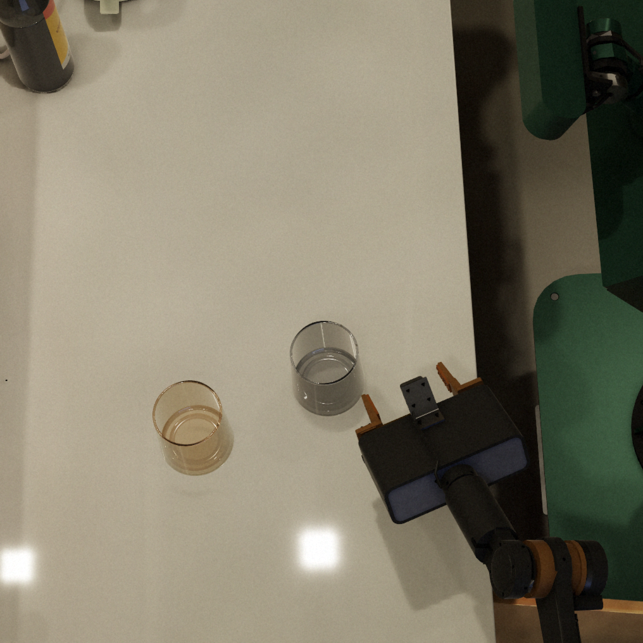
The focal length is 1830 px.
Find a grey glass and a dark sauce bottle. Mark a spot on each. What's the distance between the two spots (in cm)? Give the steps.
Grey glass: at (340, 373), depth ≈ 194.2 cm
Dark sauce bottle: at (22, 17), depth ≈ 195.9 cm
Offset across the image ≈ 50.9 cm
Depth offset = 195.9 - 194.2 = 1.7 cm
Total distance = √(offset across the image² + depth offset²) = √(50.9² + 1.7²) = 50.9 cm
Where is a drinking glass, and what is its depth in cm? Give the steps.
Pixel: (207, 439)
Edge pixels: (157, 439), (227, 416)
Size in pixels = √((227 - 157)² + (439 - 416)²) = 74 px
True size ≈ 7.4 cm
Distance from the camera = focal length × true size / size in pixels = 1830 × 7.4 / 74 = 183.0 cm
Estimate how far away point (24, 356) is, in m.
1.965
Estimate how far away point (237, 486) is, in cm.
190.0
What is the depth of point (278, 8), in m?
2.149
